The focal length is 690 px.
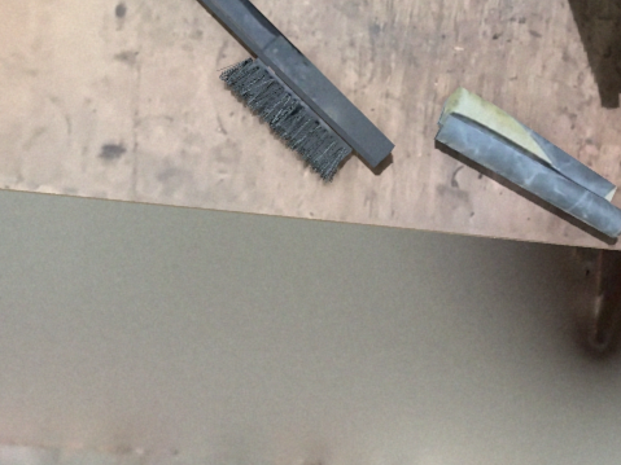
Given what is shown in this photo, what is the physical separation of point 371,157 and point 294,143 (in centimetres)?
5.5

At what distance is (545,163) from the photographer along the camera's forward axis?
499 mm

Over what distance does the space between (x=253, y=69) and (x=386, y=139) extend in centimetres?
10.7

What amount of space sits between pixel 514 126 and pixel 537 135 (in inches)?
0.74

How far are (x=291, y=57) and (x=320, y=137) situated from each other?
0.059 m

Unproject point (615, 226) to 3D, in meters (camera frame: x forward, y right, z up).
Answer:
(0.479, 0.216, 0.005)

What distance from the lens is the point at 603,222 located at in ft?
1.574

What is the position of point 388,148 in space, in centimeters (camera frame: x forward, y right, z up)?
(48.2, 5.5, 5.9)

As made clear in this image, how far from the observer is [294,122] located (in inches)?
19.26

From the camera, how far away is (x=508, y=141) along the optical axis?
49.9 centimetres

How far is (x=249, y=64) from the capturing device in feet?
1.621

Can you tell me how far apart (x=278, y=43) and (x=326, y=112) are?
5.9cm

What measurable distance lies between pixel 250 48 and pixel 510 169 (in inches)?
8.11

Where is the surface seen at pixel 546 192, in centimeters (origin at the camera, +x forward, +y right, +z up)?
(48.2, 16.7, 2.9)

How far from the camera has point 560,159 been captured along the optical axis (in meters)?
0.500

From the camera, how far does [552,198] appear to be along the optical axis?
484 millimetres

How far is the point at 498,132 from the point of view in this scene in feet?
1.638

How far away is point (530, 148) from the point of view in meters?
0.499
